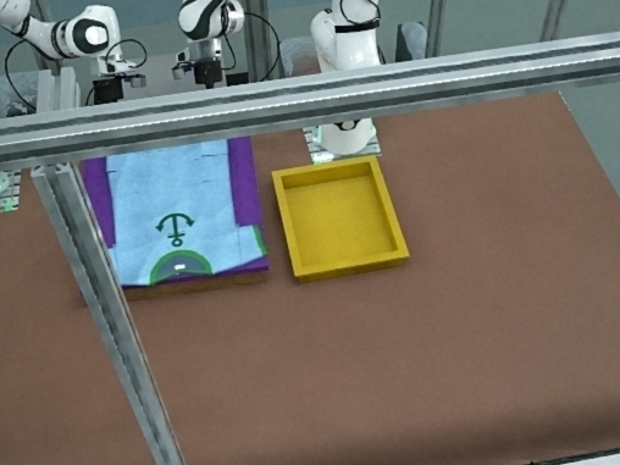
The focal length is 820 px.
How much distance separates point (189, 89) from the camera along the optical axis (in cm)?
310.6

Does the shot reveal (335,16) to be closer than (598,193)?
Yes

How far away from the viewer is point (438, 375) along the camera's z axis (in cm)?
193.3

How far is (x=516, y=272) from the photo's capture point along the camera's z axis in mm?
2098

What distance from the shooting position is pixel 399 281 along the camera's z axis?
6.856 ft

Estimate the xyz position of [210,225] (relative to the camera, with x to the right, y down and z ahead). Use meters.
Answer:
(-0.250, -0.019, 2.067)

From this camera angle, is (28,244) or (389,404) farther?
(28,244)

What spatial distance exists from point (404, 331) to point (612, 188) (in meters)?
0.73

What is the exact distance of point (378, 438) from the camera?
1844mm

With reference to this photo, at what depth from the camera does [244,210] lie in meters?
2.10

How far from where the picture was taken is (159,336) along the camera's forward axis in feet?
6.59

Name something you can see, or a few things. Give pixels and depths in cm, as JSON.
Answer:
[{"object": "tub", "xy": [339, 194], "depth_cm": 225.7}, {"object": "low rectangular platform", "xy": [222, 278], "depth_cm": 204.8}]

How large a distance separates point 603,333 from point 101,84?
1.38 metres

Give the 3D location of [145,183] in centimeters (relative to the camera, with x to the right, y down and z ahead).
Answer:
(-43.2, -12.8, 215.1)

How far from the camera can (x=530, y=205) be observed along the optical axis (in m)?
2.23

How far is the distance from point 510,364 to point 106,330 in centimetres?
113.5

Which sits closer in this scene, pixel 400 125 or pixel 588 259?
pixel 588 259

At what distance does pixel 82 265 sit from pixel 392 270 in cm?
122.8
